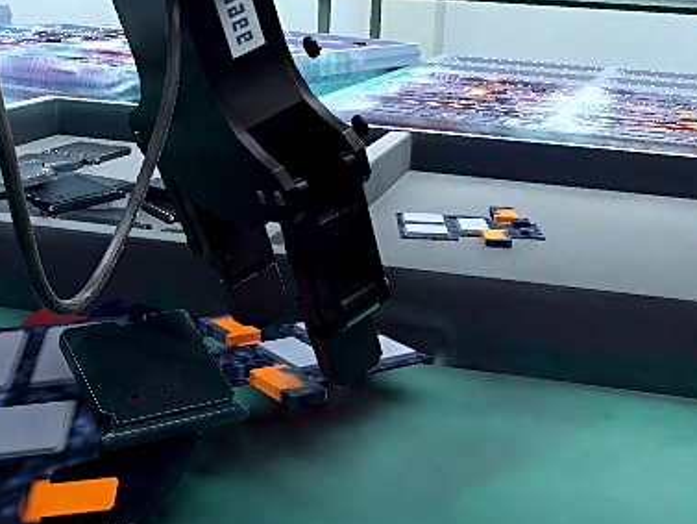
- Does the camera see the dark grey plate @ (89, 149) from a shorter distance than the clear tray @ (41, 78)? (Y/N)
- Y
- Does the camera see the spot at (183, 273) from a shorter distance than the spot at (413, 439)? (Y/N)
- N
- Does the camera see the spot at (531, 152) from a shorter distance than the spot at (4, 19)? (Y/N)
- Y
